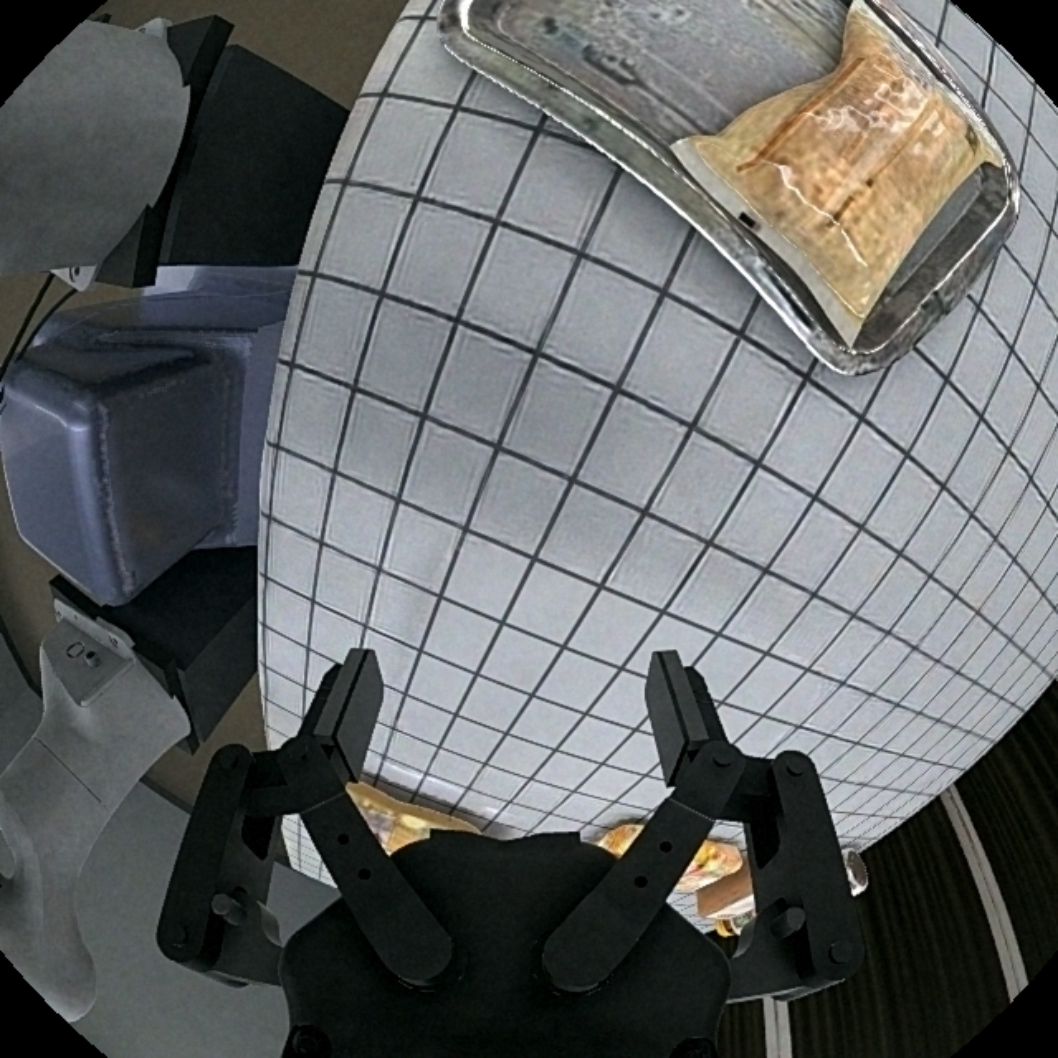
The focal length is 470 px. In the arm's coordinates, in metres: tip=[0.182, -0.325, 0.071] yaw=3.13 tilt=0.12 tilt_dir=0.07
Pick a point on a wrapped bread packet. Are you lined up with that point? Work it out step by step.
Wrapped bread packet: at (872, 161)
Going straight down, the gripper lands at: (542, 525)
Offset right in the picture: about 0.127 m
Offset up in the picture: about 0.180 m
Picture right, in the arm's axes = (cos(yaw), sin(yaw)) = (cos(3.13), sin(3.13)) = (-1.000, 0.012)
Picture up, in the arm's axes = (-sin(yaw), cos(yaw)) = (-0.012, -1.000)
Move = offset right * picture right + offset up * picture up = 0.127 * (-1.000, 0.012) + 0.180 * (-0.012, -1.000) = (-0.129, -0.178) m
Goal = tip + move = (0.182, -0.325) + (-0.129, -0.178) = (0.053, -0.503) m
Distance to move = sqrt((-0.129)^2 + (-0.178)^2) = 0.220 m
Lined up (within 0.02 m)? 0.220 >= 0.02, so no
